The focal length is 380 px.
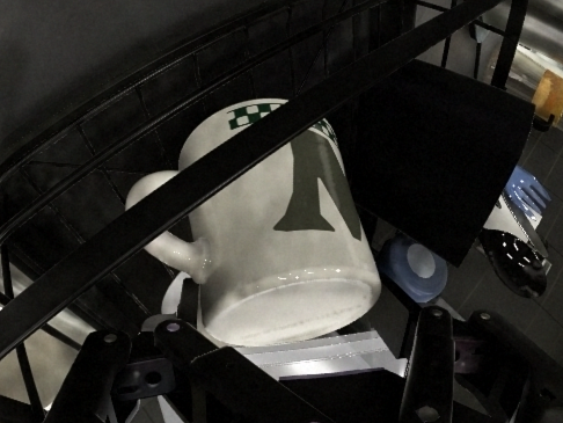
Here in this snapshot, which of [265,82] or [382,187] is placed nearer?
[265,82]

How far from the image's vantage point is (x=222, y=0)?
0.188 m

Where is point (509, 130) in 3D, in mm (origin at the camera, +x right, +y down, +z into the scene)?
(133, -48, 192)

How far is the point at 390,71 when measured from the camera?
100 millimetres

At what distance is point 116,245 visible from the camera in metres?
0.070

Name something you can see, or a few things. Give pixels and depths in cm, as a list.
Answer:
- black dish rack (64,286): 6.5 cm
- cutlery holder (453,131): 21.5 cm

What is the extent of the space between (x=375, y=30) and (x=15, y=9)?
0.239m

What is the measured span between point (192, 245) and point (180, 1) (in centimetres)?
12.6

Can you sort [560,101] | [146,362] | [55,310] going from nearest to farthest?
[55,310]
[146,362]
[560,101]

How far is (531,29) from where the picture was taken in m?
0.354

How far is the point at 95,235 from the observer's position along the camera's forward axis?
0.237 ft

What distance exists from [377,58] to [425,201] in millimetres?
188

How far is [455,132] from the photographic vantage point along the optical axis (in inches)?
8.45

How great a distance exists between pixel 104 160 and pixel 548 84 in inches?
27.29

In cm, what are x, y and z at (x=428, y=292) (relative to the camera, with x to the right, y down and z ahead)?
(14.2, 7.4, 34.1)

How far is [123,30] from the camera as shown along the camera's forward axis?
159 mm

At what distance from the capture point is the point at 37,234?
164mm

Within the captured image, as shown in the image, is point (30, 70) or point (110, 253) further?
point (30, 70)
